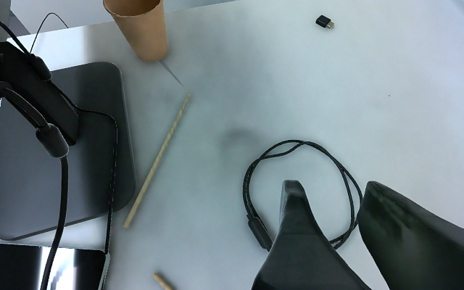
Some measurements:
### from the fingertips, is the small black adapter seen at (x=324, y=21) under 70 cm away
yes

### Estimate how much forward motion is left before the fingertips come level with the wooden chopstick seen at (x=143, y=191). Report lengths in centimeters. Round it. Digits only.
15

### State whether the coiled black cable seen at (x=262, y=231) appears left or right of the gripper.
left

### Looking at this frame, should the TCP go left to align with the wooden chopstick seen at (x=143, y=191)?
yes

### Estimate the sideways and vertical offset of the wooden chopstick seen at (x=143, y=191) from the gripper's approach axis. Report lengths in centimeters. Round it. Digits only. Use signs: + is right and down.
-15, 10

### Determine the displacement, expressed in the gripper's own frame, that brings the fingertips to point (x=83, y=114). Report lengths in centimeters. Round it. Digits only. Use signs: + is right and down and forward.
-24, 4, 22

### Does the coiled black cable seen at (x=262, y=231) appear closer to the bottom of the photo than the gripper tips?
yes

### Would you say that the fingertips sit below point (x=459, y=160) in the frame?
yes

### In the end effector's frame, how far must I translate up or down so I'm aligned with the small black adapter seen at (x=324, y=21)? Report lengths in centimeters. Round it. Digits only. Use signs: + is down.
-8

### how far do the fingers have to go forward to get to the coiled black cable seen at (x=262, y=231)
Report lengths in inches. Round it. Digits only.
5

